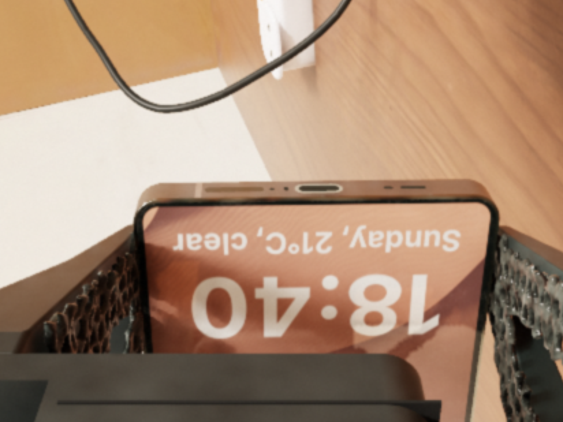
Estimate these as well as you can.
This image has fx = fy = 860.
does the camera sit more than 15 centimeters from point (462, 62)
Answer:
yes
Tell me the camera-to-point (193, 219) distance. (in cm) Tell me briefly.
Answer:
It's 16.9 centimeters away.
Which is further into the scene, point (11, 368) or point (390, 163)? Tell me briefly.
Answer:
Point (390, 163) is farther.
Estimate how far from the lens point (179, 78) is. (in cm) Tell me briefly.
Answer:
Close to 104.5 centimeters.
